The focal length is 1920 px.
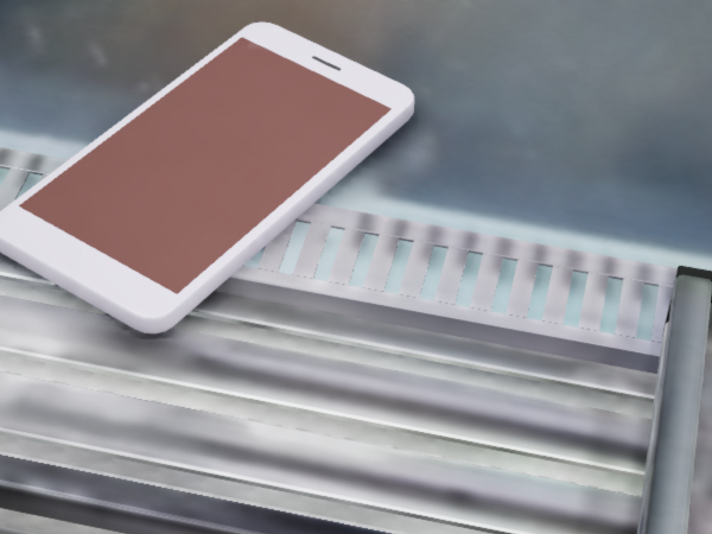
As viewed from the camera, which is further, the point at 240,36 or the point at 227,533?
the point at 240,36

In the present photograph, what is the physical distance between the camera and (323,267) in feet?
1.933

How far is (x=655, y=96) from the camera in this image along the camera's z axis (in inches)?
25.98

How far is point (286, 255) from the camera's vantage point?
1.943ft

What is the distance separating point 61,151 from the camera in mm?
623

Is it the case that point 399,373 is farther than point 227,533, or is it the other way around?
point 399,373

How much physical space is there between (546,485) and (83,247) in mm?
158

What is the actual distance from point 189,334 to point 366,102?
4.48 inches

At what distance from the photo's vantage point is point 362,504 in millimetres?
525

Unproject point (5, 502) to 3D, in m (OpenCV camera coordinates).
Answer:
(-0.096, 0.065, 0.527)

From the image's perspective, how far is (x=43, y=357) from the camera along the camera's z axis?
1.833 ft

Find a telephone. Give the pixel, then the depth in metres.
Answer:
[288, 102], 0.634 metres

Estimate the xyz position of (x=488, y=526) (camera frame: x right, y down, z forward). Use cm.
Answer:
(3.6, 7.0, 52.1)

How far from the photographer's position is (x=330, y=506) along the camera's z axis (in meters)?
0.532

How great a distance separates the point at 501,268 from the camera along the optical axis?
0.593 meters

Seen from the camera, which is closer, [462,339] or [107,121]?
[462,339]

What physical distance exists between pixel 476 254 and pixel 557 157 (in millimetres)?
57

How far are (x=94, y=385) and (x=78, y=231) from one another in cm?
5.1
